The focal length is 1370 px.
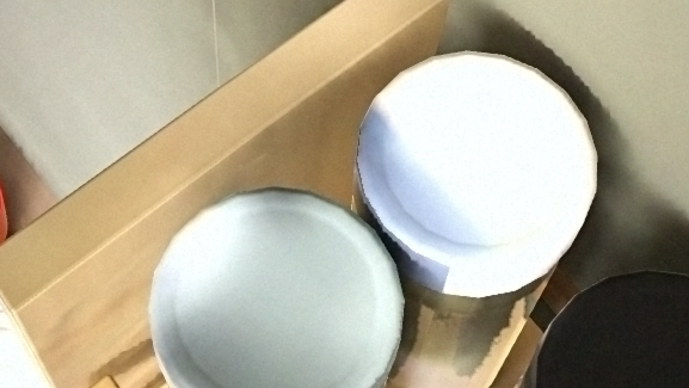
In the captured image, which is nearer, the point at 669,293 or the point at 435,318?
the point at 669,293

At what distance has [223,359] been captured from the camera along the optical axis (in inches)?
8.38

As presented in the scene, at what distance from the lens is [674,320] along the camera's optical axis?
0.22 metres

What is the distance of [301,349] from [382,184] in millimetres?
30

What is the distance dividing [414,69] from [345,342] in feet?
0.16

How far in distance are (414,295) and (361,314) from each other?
0.083 feet

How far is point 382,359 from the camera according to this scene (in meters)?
0.21

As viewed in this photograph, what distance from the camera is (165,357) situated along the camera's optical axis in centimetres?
21.3

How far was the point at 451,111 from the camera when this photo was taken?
230 millimetres

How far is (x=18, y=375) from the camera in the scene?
2.916 feet

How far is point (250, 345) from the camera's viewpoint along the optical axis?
0.702ft

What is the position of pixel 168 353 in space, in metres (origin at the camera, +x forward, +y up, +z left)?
(0.212, -0.025, 0.027)

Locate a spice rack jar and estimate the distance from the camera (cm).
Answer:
(244, 301), 21.7 cm

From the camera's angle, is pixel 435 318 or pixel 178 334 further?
pixel 435 318

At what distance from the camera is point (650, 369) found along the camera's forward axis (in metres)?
0.22

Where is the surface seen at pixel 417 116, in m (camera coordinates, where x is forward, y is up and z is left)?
(0.230, 0.013, -0.012)

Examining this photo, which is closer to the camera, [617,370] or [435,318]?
[617,370]

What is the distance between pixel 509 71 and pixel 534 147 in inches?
0.57
